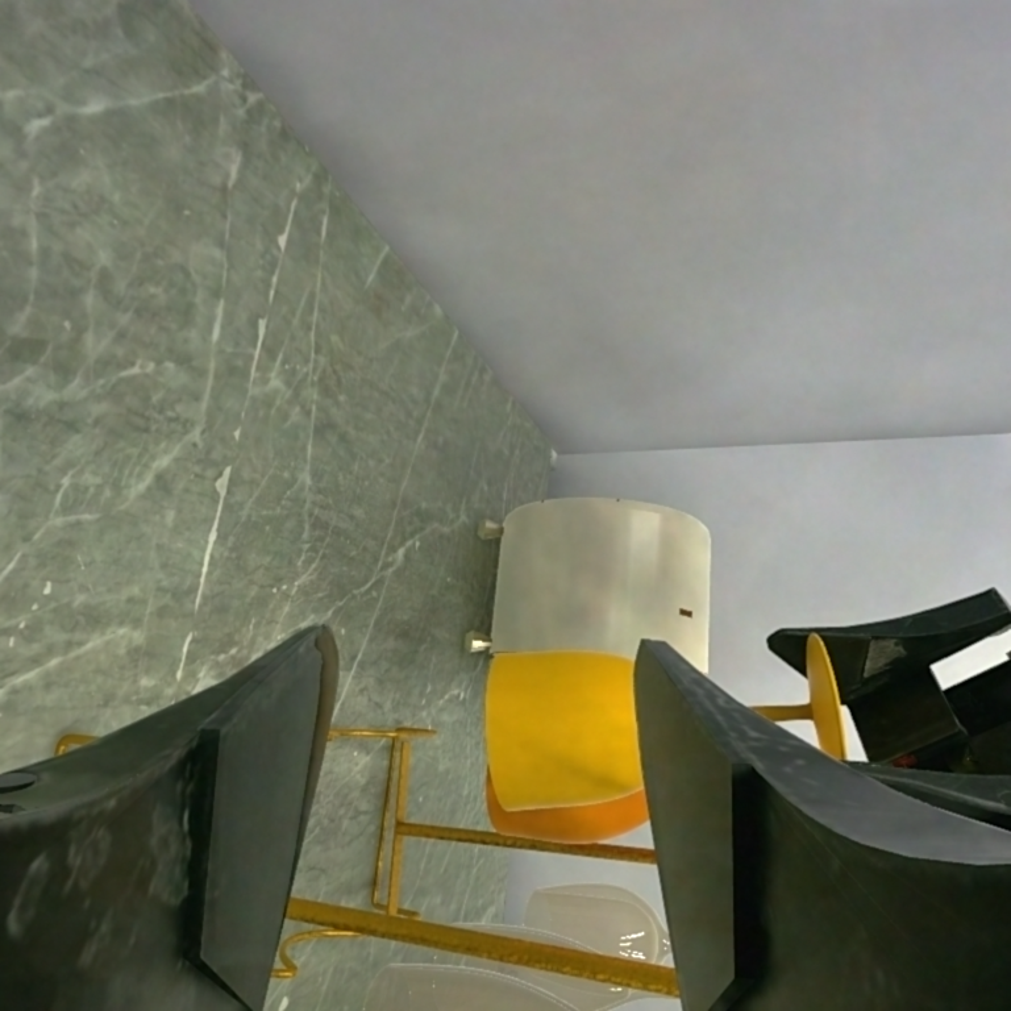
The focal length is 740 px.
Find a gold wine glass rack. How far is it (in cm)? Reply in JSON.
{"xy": [552, 956], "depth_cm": 31.6}
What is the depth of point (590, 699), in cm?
36.2
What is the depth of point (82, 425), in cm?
40.5
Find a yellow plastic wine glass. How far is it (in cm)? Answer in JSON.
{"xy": [568, 747], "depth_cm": 35.7}
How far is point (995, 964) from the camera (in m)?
0.04
